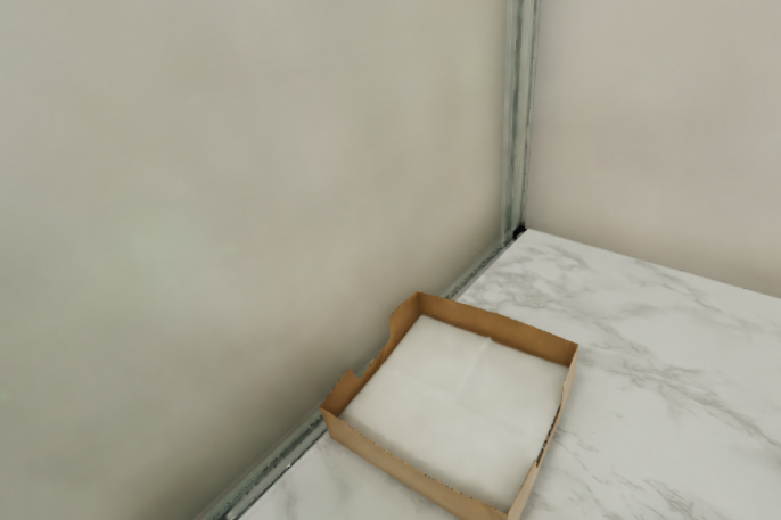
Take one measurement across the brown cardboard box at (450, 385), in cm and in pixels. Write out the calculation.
Physical size ≈ 22.6 cm
Edges: (409, 488), (482, 309)
Apparent size = √((482 - 409)² + (488 - 309)²) = 193 px
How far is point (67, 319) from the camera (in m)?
0.32
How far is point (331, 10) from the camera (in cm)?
39.2
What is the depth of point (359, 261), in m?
0.54
